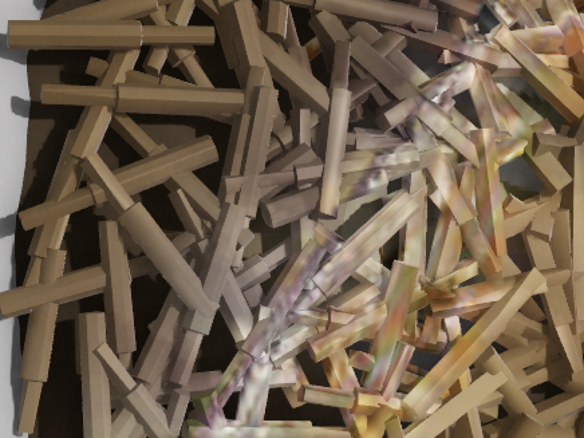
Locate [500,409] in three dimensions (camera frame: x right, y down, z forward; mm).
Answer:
(39, 35, 420)

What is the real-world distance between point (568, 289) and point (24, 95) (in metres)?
0.104

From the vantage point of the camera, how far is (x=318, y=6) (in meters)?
0.405

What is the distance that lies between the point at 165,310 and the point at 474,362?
5.7 centimetres

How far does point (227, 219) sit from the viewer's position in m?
0.392

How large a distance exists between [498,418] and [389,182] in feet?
0.163

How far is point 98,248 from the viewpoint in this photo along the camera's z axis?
398 mm

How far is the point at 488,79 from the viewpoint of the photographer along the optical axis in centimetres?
41.3

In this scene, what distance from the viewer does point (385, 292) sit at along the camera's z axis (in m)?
0.403

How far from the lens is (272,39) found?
40.4 cm

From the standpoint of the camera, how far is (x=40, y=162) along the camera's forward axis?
1.308 feet

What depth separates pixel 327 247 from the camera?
1.310ft

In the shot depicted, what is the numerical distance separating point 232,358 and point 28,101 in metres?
0.058

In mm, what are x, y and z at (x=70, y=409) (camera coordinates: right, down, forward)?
(-39, 33, 398)

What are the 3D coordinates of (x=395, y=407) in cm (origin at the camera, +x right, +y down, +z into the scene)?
(1.8, 3.3, 40.2)

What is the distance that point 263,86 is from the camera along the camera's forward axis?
0.397 m

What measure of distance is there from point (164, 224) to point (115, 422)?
36mm
